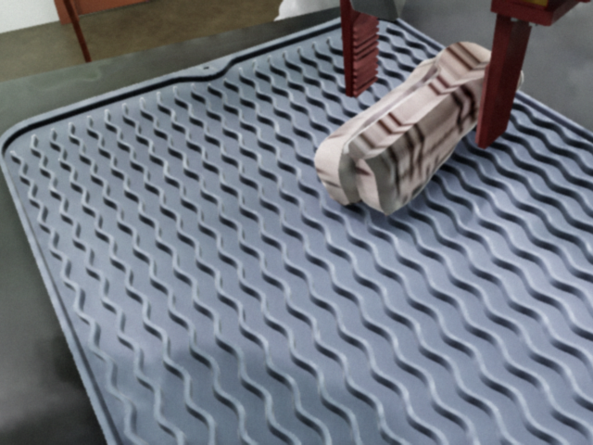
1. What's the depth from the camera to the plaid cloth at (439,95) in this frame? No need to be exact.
37 cm
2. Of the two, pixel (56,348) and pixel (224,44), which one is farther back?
pixel (224,44)
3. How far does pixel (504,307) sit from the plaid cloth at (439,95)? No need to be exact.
12 cm
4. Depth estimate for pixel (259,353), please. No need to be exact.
29 cm
